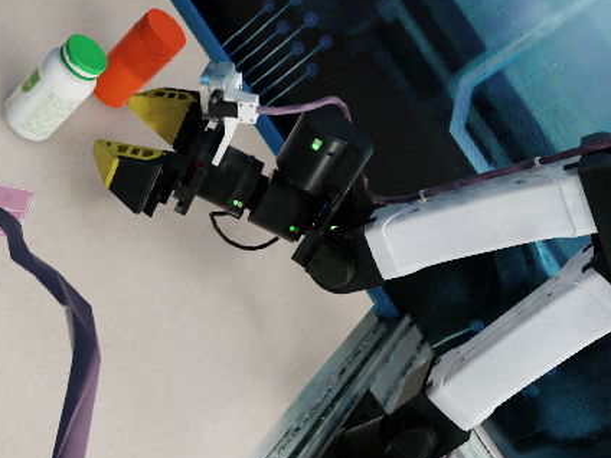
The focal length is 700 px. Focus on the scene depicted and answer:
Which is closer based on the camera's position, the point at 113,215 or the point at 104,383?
the point at 104,383

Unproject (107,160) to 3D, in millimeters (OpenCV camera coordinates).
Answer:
(-170, -59, 589)

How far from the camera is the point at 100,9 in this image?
2.723 feet

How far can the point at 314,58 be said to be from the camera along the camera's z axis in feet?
3.22

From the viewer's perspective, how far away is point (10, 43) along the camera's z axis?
68.4cm

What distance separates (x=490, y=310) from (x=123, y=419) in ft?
1.91

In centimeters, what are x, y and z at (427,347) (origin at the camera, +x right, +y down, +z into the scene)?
(17.5, 17.2, 103.6)

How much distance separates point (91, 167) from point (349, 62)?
422mm

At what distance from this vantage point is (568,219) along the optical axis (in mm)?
554

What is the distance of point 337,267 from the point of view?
0.62 meters

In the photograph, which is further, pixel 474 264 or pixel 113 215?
pixel 474 264

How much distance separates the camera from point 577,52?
850mm

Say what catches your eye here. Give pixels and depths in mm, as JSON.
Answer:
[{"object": "white pill bottle", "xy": [42, 117], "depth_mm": 617}]

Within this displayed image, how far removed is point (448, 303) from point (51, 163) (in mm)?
596

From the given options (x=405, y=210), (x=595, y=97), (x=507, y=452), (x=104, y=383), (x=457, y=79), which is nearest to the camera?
(x=104, y=383)

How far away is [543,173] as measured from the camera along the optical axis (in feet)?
1.83

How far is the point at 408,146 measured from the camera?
37.99 inches

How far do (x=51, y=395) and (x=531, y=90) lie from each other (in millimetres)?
660
